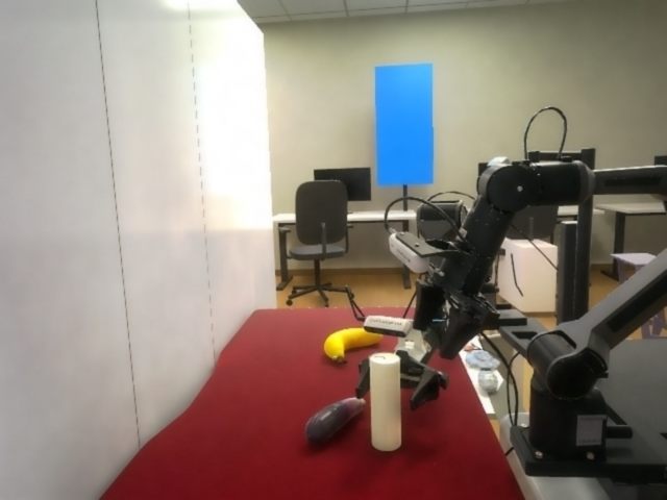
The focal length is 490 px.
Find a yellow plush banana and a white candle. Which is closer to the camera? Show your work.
Yellow plush banana: pixel (355, 335), depth ≈ 125.3 cm
White candle: pixel (379, 379), depth ≈ 78.3 cm
Depths: 78.3 < 125.3
Closer to the camera: white candle
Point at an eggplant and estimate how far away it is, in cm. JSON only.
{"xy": [325, 417], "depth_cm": 83.0}
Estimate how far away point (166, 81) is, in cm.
98.3
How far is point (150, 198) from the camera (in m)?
0.906
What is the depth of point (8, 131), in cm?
55.7
